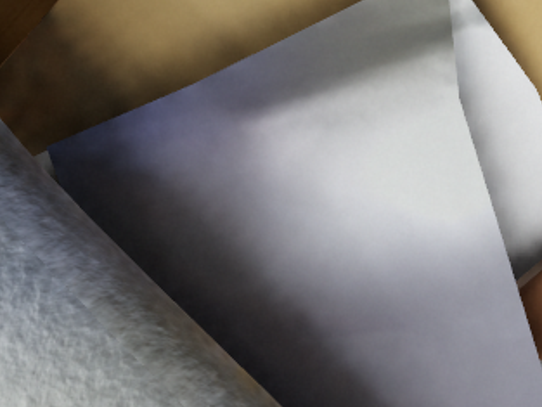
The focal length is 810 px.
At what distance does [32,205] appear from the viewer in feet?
0.501

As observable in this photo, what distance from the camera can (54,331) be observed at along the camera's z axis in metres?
0.143

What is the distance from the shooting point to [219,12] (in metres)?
0.207

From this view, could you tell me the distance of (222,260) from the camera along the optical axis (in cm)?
18.8

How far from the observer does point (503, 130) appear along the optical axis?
0.191m

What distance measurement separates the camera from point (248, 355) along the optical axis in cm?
18.9

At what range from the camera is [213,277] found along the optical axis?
189 millimetres

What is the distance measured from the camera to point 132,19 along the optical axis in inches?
8.33

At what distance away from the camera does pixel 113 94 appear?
0.214 meters
